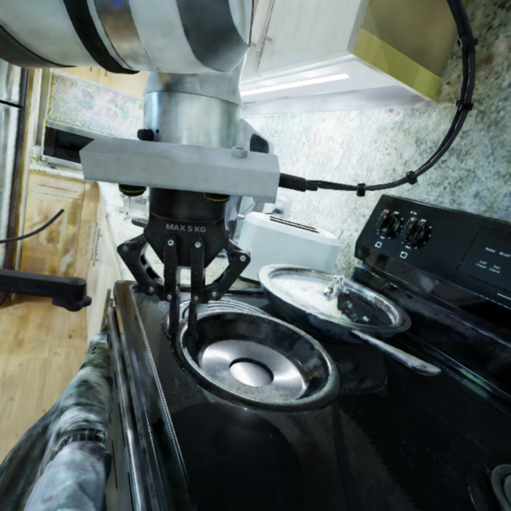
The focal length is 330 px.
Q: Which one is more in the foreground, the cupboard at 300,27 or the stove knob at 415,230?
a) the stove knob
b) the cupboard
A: a
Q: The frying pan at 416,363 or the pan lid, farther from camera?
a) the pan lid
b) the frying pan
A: a
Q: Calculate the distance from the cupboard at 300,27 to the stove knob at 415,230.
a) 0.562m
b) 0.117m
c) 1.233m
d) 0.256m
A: a
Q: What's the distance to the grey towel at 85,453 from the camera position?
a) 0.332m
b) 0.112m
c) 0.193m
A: a
